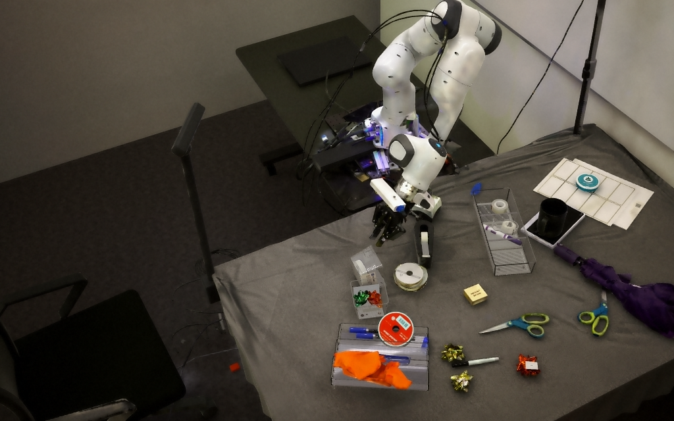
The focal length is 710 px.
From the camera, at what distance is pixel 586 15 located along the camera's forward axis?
8.213 feet

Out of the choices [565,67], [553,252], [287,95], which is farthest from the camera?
[287,95]

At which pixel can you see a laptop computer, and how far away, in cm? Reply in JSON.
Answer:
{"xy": [301, 60], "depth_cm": 303.8}

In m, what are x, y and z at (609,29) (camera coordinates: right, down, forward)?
(0.933, -0.620, 2.421)

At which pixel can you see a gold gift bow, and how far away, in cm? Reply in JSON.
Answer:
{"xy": [453, 354], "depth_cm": 194.3}

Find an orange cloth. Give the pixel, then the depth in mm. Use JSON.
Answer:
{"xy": [389, 373], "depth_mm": 1803}

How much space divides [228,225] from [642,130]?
73.61 inches

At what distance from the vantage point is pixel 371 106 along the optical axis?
2.638 m

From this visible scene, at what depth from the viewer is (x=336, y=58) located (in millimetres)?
3035

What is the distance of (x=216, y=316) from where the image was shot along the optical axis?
300.8cm

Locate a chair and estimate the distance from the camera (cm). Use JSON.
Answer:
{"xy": [51, 362], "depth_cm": 233.5}

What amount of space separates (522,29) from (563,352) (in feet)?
4.796

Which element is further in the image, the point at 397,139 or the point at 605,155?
the point at 605,155

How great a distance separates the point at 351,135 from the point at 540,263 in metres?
0.812

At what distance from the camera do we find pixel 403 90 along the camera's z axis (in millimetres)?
2317

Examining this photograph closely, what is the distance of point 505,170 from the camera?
250.1 cm

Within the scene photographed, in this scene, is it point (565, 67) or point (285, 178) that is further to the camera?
point (285, 178)

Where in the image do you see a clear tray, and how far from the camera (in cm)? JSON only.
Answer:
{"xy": [501, 254], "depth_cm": 221.6}

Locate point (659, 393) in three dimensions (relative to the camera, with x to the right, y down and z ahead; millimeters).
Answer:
(953, 542, 2095)

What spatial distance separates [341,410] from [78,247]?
195.9cm

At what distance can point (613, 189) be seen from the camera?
2.397 metres

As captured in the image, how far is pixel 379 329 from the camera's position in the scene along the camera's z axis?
6.482 ft
